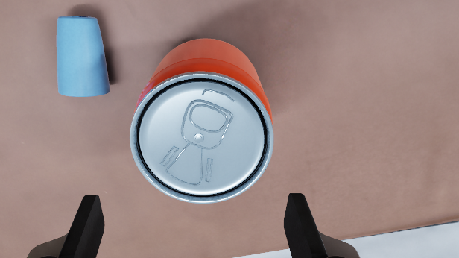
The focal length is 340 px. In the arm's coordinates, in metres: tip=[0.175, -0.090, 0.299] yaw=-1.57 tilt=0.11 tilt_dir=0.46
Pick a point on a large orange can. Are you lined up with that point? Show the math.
Large orange can: pixel (200, 118)
Spot straight below the gripper: (206, 74)
Gap right in the image ≈ -0.006 m
Gap up in the image ≈ -0.052 m
Image right, in the arm's axes = (cos(yaw), sin(yaw)) = (cos(-1.57), sin(-1.57)) = (0.001, -1.000)
Image up, in the arm's axes = (-sin(yaw), cos(yaw)) = (1.000, 0.001)
Move = gap right * image right + gap up * image up = -0.006 * (0.001, -1.000) + (-0.052) * (1.000, 0.001) = (-0.052, 0.006) m
Goal = tip + move = (0.175, -0.090) + (-0.052, 0.006) = (0.123, -0.084) m
Length of the move = sqrt((-0.052)^2 + 0.006^2) = 0.052 m
Lined up (within 0.02 m)? 0.052 >= 0.02, so no
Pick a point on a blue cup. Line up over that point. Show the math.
Blue cup: pixel (89, 71)
Spot straight below the gripper: (206, 74)
Gap right in the image ≈ -0.175 m
Gap up in the image ≈ -0.037 m
Image right, in the arm's axes = (cos(yaw), sin(yaw)) = (cos(-1.57), sin(-1.57)) = (0.001, -1.000)
Image up, in the arm's axes = (-sin(yaw), cos(yaw)) = (1.000, 0.001)
Move = gap right * image right + gap up * image up = -0.175 * (0.001, -1.000) + (-0.037) * (1.000, 0.001) = (-0.037, 0.175) m
Goal = tip + move = (0.175, -0.090) + (-0.037, 0.175) = (0.138, 0.085) m
Length of the move = sqrt((-0.037)^2 + 0.175^2) = 0.179 m
Already lined up (within 0.02 m)? 0.179 >= 0.02, so no
